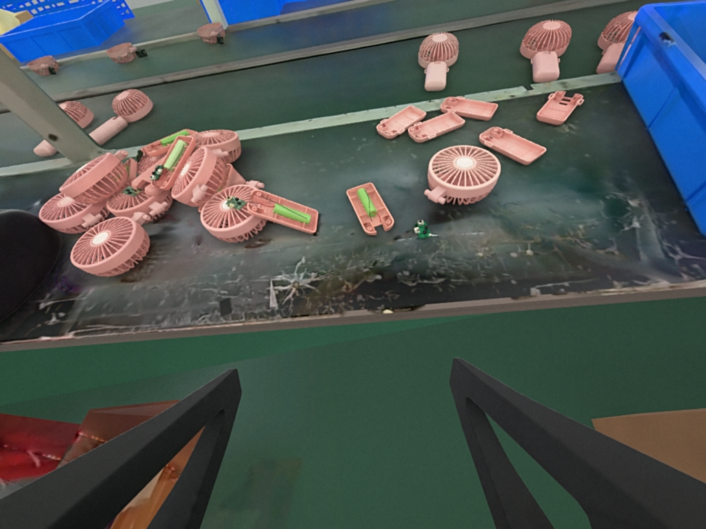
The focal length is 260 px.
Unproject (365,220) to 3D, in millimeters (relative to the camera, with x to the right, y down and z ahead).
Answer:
(18, -63, 372)

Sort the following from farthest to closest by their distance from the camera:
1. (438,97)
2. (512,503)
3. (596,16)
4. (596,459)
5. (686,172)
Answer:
1. (596,16)
2. (438,97)
3. (686,172)
4. (512,503)
5. (596,459)

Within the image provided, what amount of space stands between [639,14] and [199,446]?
743 mm

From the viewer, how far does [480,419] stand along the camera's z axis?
0.094 metres

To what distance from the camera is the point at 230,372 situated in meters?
0.101

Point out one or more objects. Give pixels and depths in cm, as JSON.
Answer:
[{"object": "pink cover", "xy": [555, 109], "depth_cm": 44.8}]

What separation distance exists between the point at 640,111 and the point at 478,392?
1.948 ft

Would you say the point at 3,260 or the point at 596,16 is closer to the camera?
the point at 3,260

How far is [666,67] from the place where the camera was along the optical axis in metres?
0.365

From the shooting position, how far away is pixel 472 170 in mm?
335

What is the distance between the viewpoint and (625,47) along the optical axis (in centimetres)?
45.4

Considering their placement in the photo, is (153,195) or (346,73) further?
(346,73)

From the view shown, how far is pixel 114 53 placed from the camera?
0.915 m

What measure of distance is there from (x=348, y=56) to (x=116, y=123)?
0.618 m

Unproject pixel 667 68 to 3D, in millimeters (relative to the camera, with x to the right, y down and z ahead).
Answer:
(435, -271, 363)

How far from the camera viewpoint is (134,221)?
37.7 centimetres

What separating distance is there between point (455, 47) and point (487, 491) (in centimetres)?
76.9

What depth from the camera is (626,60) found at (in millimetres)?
457
